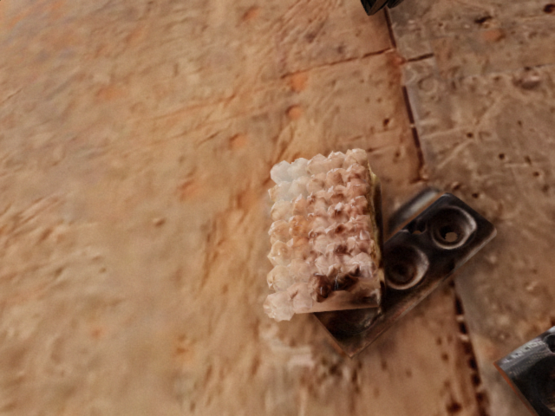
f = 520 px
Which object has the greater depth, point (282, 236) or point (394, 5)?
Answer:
Point (394, 5) is more distant.
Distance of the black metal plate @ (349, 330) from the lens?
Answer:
The camera is 0.227 metres from the black metal plate @ (349, 330).
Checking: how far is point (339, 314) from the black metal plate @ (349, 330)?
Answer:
Estimated: 0.009 metres.
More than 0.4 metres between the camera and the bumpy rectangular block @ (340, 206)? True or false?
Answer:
False
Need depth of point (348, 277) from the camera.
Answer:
Close to 0.209 metres.
